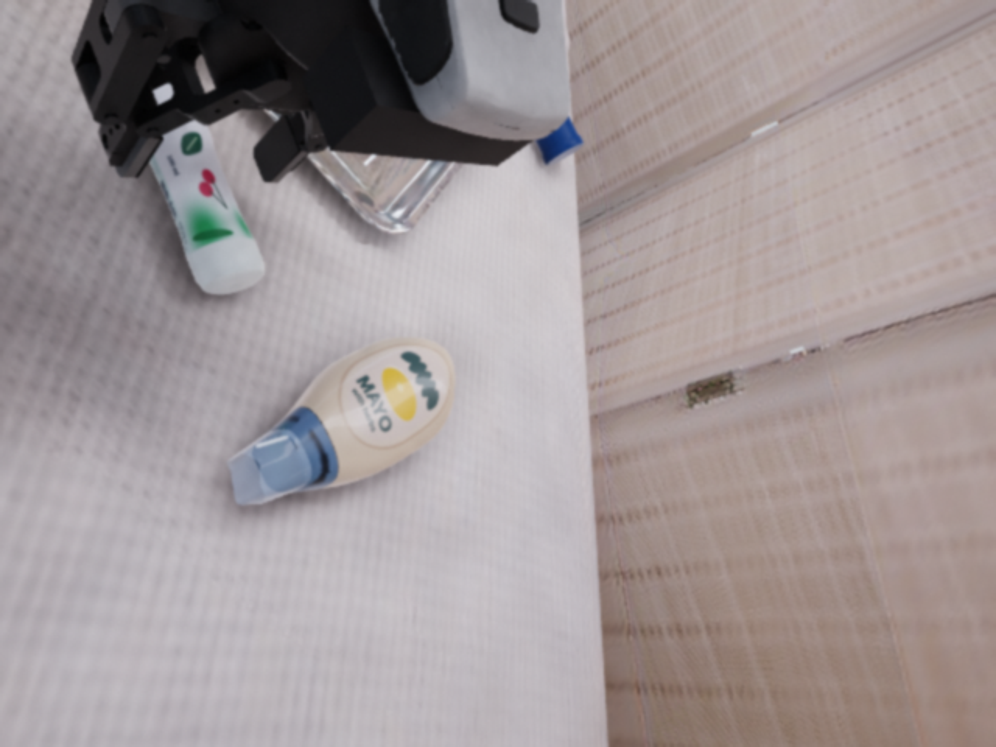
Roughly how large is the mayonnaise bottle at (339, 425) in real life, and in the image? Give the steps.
True size ≈ 14.2 cm
Opposite edges: (232, 479), (454, 368)
Size in the image = sqrt((454 - 232)^2 + (479 - 368)^2) = 248 px
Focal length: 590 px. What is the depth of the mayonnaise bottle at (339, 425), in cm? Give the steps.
Distance from the camera = focal length * true size / size in the image = 590 * 14.2 / 248 = 33.8 cm
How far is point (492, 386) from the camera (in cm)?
48.5
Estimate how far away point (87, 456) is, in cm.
26.8
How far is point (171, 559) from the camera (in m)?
0.282
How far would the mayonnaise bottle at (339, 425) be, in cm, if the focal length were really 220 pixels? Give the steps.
Distance from the camera = focal length * true size / size in the image = 220 * 14.2 / 248 = 12.6 cm
